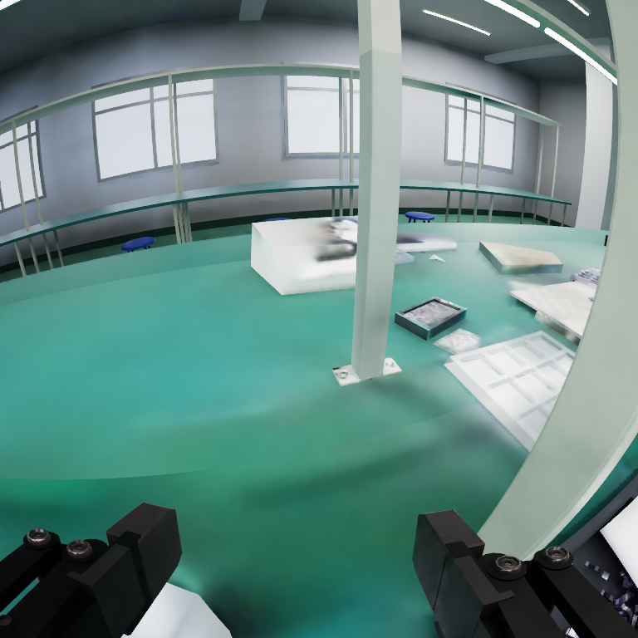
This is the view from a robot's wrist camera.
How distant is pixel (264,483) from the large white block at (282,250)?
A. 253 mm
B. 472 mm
B. 472 mm
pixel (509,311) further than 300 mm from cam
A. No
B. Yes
B. Yes
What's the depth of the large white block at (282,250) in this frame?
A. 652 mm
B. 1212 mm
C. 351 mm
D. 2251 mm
A. 652 mm
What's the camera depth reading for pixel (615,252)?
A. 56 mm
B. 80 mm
B. 80 mm
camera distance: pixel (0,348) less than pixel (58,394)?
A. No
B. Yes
A. No
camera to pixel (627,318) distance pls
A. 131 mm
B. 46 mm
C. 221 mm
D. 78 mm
D. 78 mm
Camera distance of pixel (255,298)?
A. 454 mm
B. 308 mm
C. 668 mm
C. 668 mm
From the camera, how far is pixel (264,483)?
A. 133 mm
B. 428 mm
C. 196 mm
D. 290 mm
D. 290 mm
